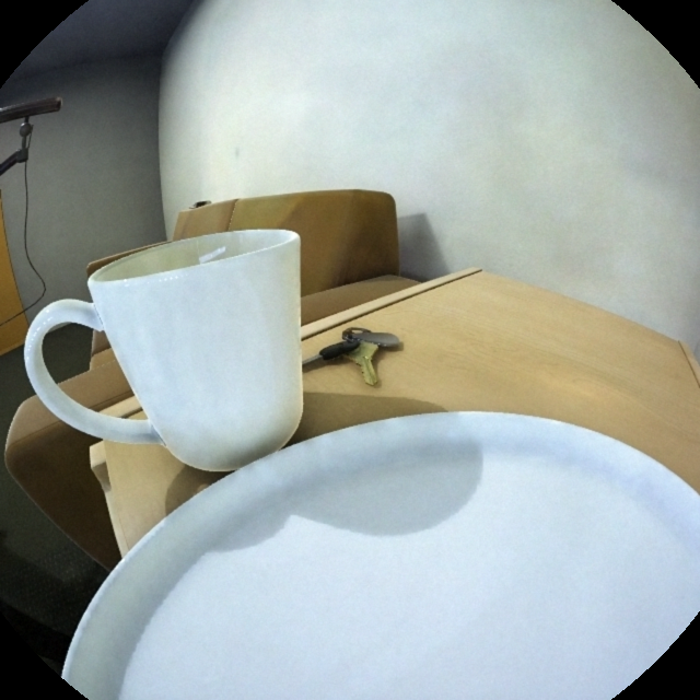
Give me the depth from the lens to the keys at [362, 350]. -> About 22.1 cm.
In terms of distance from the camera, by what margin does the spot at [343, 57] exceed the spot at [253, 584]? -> Something like 55.0 cm.
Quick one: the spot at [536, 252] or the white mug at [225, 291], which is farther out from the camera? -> The spot at [536, 252], by depth.
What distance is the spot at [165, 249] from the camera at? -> 13.4 cm from the camera.
